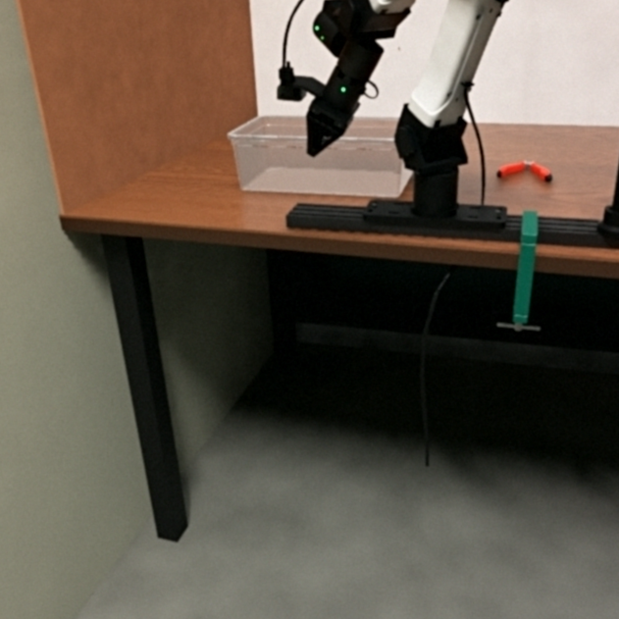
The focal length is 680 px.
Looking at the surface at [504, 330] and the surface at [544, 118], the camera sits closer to the surface at [544, 118].
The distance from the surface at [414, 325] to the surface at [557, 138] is 0.81 m.
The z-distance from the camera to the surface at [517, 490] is 1.55 m.
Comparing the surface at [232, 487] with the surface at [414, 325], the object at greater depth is the surface at [414, 325].
